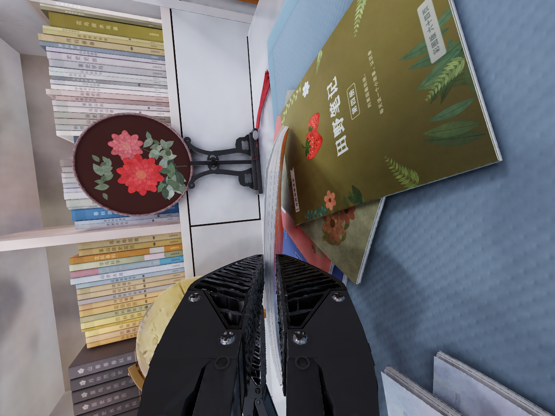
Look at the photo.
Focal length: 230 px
I need to know which of the olive green book seen at (400,121) and the round floral fan seen at (141,162) is farther from the camera. -> The round floral fan.
I need to know which of the shelf book seen at (109,341) and the spot at pixel (517,63) is farther from the camera. -> The shelf book seen at (109,341).
I need to know which of the spot at pixel (72,407) and the spot at pixel (379,329) is farther from the camera. -> The spot at pixel (72,407).
I need to know which of the spot at pixel (511,388) and the spot at pixel (39,28) is farther from the camera. -> The spot at pixel (39,28).
